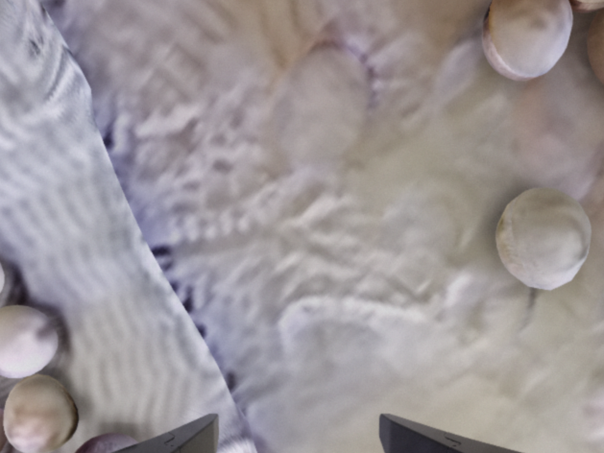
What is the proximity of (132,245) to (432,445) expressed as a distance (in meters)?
0.153

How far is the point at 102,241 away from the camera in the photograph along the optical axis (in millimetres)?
193

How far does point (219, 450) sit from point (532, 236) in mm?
209

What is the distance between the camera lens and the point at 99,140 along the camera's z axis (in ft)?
0.592

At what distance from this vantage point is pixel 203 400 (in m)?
0.204

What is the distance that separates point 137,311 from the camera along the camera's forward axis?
198 mm

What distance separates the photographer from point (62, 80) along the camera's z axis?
18.2 cm

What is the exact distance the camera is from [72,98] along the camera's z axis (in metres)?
0.181

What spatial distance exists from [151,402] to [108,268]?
0.271ft

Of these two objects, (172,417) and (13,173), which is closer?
(13,173)

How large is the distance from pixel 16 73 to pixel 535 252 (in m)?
0.289

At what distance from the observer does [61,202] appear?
19.4 cm

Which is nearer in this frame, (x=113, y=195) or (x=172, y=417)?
(x=113, y=195)

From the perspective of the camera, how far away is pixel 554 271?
22.9 cm

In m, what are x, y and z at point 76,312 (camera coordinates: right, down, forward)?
(-0.124, 0.047, 0.205)

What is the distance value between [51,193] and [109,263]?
4.7 cm

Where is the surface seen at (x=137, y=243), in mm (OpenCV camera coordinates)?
(-83, 9, 192)

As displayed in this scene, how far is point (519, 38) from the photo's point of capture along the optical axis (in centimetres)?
20.2

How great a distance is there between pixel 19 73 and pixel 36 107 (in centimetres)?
2.1

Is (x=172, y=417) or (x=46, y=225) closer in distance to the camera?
(x=46, y=225)

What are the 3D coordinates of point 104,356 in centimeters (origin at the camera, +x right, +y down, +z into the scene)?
(-11.0, 7.2, 20.7)
